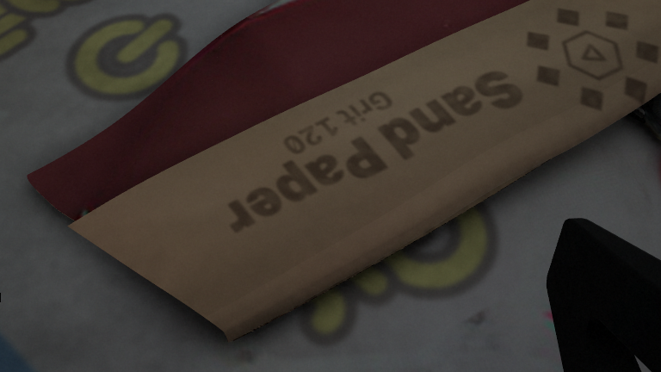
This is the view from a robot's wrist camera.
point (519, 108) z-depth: 18.9 centimeters
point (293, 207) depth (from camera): 17.2 centimeters
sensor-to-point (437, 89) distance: 18.9 centimeters
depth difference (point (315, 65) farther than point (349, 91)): 4.2 centimeters
